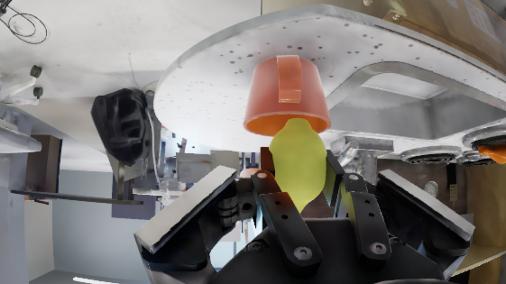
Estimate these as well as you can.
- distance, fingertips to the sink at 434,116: 31 centimeters
